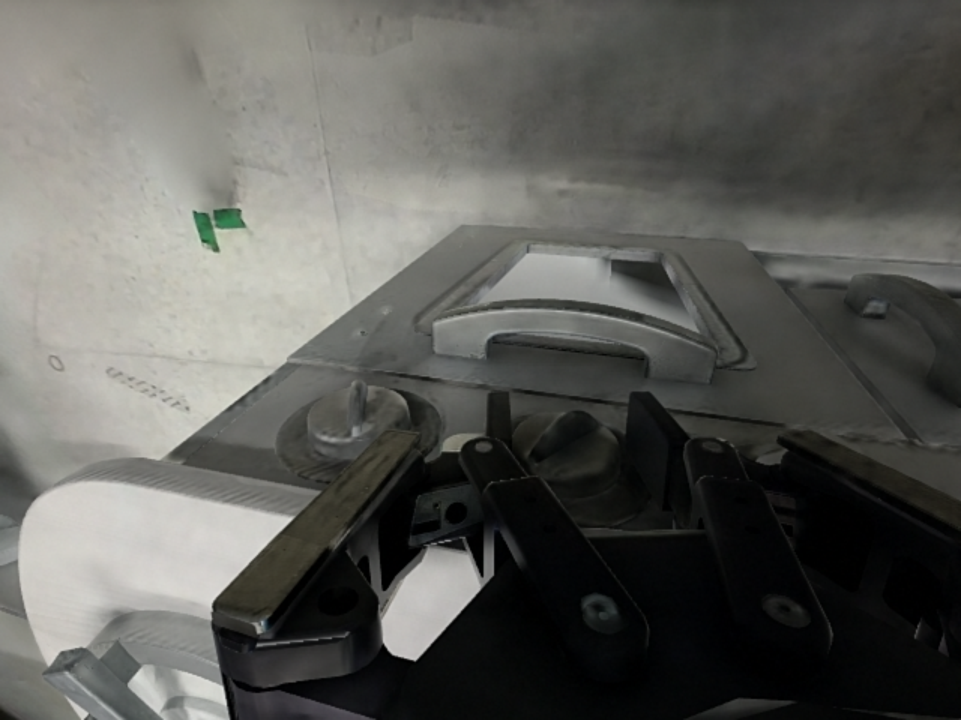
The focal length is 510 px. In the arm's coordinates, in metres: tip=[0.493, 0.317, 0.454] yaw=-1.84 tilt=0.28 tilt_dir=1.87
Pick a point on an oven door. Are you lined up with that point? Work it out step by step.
Oven door: at (590, 308)
Going straight down, the gripper lands at: (604, 207)
Error right in the picture ≈ 0.004 m
Error up in the picture ≈ 0.017 m (measured in the arm's xy plane; from this camera angle, the point appears below the landing spot)
Picture right, in the arm's axes = (cos(yaw), sin(yaw)) = (cos(-1.84), sin(-1.84)) = (-0.266, -0.964)
Picture up, in the arm's axes = (-sin(yaw), cos(yaw)) = (0.964, -0.266)
Move = error right × picture right + error up × picture up = 0.004 × (-0.266, -0.964) + 0.017 × (0.964, -0.266) = (0.015, -0.008) m
New position = tip + move = (0.493, 0.317) + (0.015, -0.008) = (0.508, 0.309) m
Distance to move = √(0.015² + (-0.008)²) = 0.017 m
Lined up (within 0.02 m)? 0.017 < 0.02, so yes
